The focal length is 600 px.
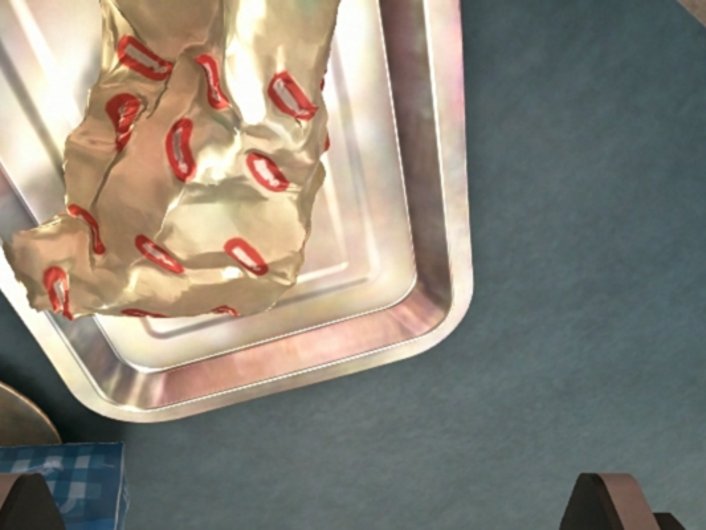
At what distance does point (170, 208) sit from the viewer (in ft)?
0.598

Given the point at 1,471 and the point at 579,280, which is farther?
the point at 579,280

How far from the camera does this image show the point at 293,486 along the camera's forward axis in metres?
0.362

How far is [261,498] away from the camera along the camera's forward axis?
362 millimetres

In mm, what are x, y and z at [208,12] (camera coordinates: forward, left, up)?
(155, 38, 66)

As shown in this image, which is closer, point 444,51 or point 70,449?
point 444,51

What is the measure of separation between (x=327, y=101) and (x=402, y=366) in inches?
6.08

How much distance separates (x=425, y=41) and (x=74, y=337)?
18.0cm

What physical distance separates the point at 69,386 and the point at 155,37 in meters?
0.162

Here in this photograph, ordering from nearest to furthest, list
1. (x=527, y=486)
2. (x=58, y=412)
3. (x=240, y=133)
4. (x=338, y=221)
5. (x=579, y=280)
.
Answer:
(x=240, y=133) → (x=338, y=221) → (x=58, y=412) → (x=579, y=280) → (x=527, y=486)

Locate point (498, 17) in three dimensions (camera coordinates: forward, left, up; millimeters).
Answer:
(219, -53, 89)

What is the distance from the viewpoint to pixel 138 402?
0.899 ft

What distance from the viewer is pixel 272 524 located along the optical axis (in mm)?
381

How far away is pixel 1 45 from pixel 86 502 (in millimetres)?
184

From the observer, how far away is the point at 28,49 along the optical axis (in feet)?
0.618

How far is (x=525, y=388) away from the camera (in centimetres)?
35.4

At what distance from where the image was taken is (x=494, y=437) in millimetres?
377
